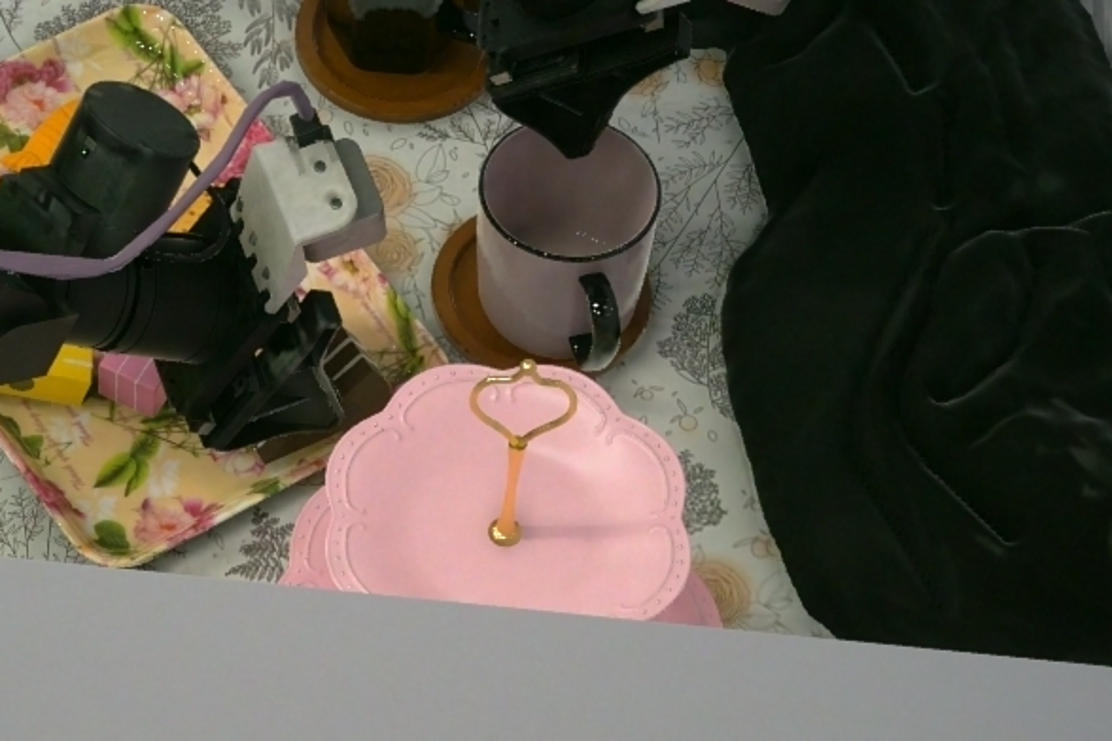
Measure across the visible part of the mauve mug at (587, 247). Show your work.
Actual size: about 8.5 cm
Edge pixels: (476, 242), (650, 250)
Size in pixels = sqrt((650 - 476)^2 + (250 - 242)^2) = 174 px
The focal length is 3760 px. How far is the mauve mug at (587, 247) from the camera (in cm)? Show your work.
Distance from the camera = focal length * actual size / size in pixels = 3760 * 8.5 / 174 = 183.7 cm
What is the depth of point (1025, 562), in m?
1.761
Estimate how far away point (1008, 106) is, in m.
1.918
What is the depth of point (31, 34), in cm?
198.5
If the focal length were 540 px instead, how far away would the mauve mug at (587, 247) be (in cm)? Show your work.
Distance from the camera = focal length * actual size / size in pixels = 540 * 8.5 / 174 = 26.4 cm
